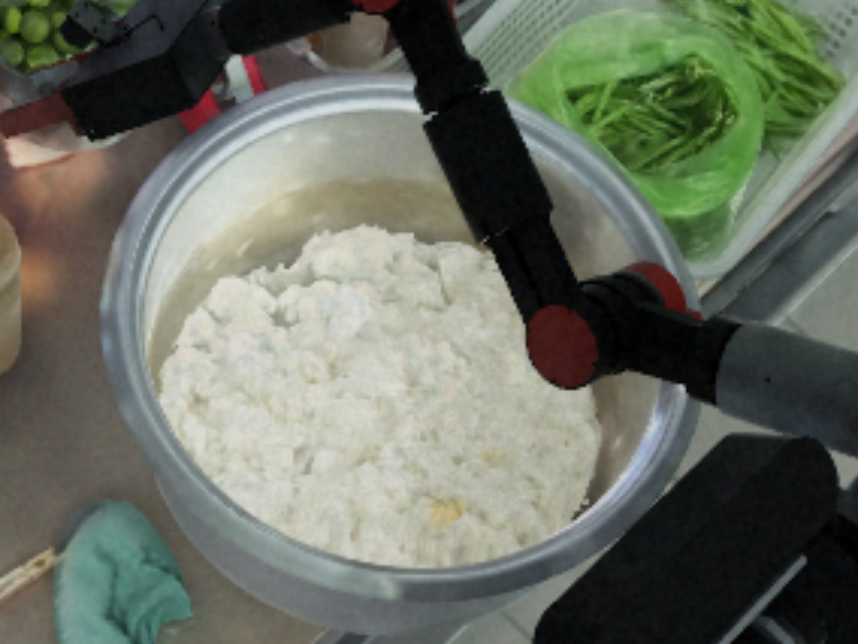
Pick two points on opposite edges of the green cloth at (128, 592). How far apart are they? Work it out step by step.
Physical size ≈ 9.8 cm
Edges: (54, 592), (186, 592)
Apparent size = 186 - 54 = 132 px
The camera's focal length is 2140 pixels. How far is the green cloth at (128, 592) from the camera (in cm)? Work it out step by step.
Distance = focal length · physical size / apparent size = 2140 · 9.8 / 132 = 158.9 cm
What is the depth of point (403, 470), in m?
1.646
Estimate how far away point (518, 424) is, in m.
1.682
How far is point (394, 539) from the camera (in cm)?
163.6
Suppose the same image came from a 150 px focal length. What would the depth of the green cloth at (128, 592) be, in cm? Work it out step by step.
Distance = focal length · physical size / apparent size = 150 · 9.8 / 132 = 11.1 cm
